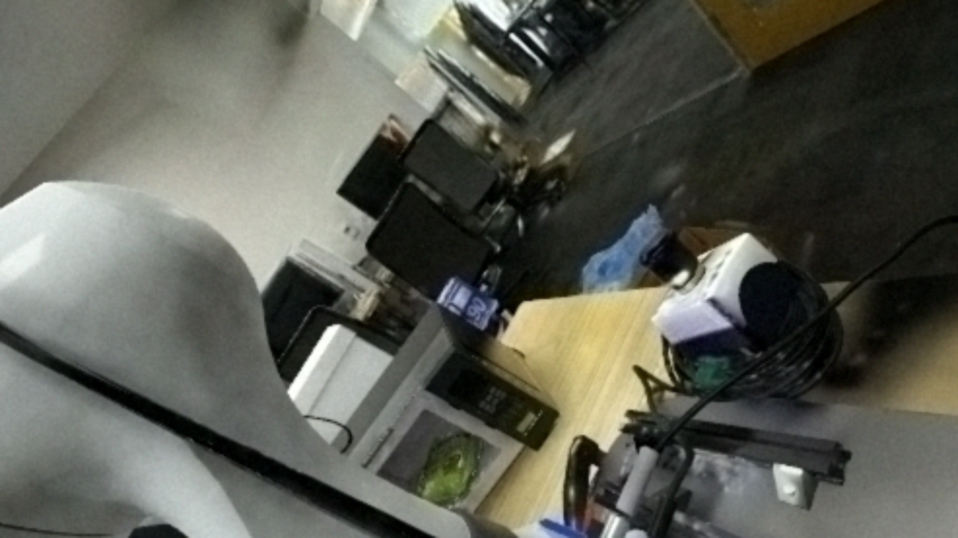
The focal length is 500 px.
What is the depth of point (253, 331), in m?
0.23
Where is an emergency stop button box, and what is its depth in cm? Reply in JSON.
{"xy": [708, 313], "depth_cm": 37.1}
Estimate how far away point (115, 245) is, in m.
0.19
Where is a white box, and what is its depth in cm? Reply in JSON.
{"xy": [317, 371], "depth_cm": 138.5}
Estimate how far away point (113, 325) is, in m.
0.18
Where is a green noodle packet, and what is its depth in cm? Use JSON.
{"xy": [459, 451], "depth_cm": 97.3}
